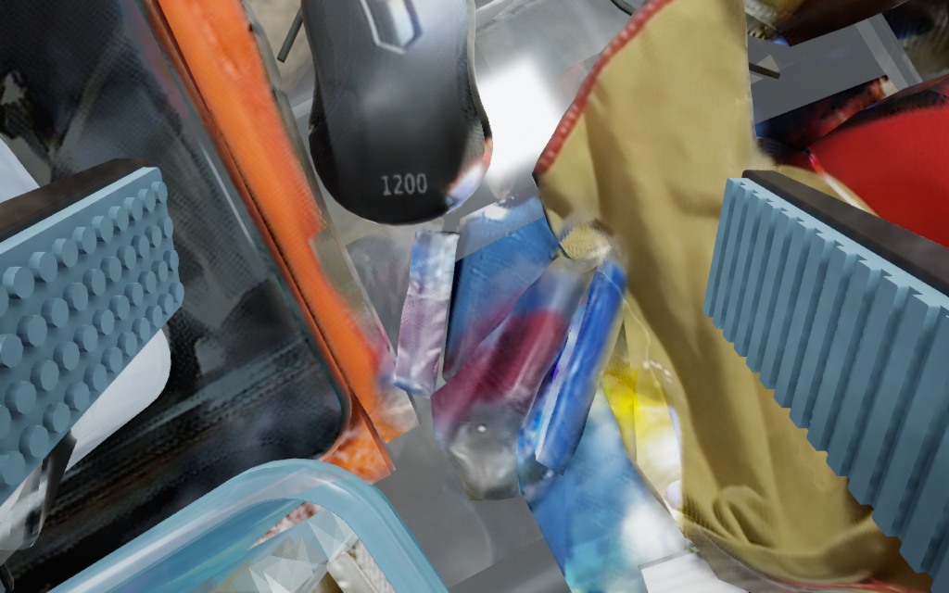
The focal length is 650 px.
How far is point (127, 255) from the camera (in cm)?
8.3
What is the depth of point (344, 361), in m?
0.24
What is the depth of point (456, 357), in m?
0.26
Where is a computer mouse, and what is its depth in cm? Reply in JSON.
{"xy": [375, 149], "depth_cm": 23.7}
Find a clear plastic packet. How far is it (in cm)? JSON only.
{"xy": [543, 312], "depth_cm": 22.5}
